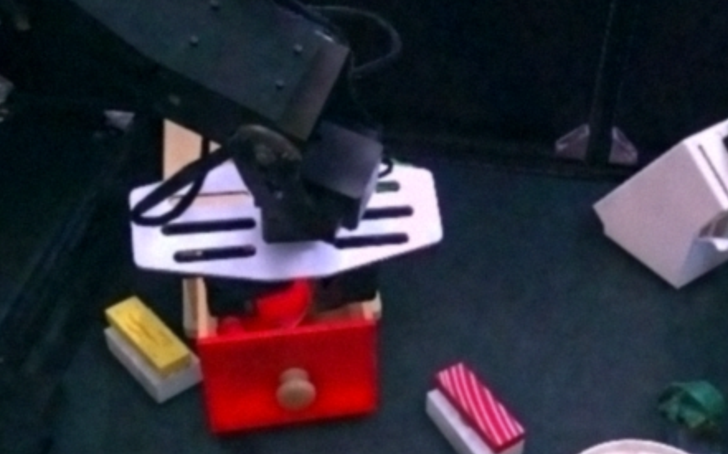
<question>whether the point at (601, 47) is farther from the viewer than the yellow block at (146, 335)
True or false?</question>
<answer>true</answer>
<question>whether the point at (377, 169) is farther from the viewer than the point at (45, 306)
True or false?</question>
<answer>false</answer>
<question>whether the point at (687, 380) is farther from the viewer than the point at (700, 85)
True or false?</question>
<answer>false</answer>
